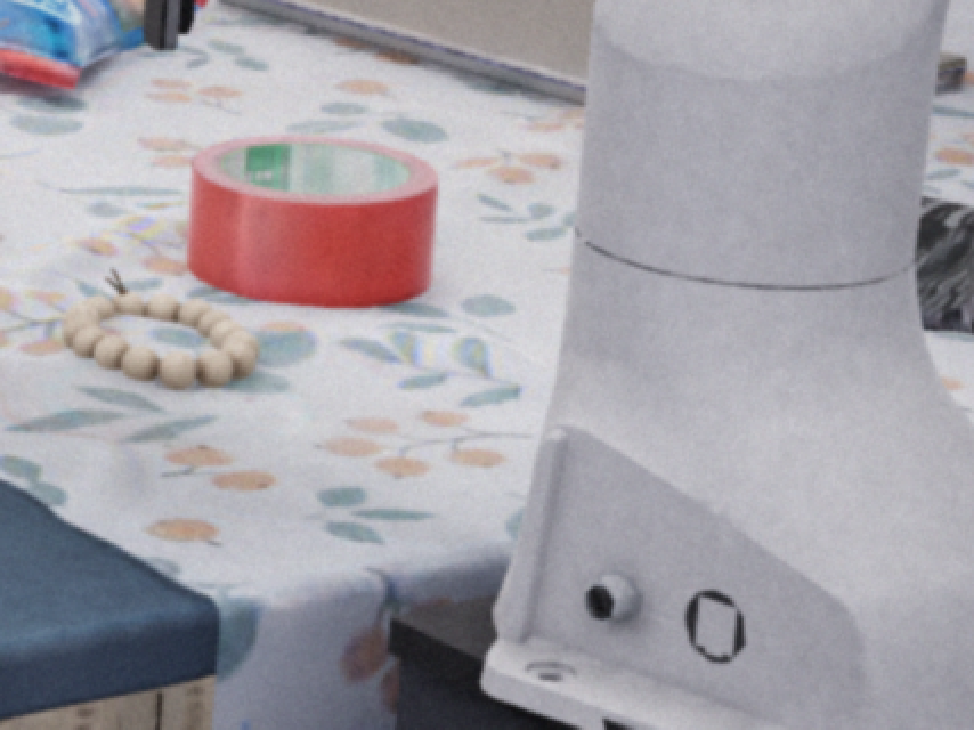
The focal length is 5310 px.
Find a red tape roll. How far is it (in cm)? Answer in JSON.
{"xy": [354, 229], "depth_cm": 210.4}
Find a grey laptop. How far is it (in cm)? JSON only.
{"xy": [534, 10], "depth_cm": 255.1}
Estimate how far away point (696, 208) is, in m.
1.66
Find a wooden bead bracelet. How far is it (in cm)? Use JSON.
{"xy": [229, 366], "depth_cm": 200.0}
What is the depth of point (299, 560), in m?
1.82
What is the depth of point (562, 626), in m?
1.71
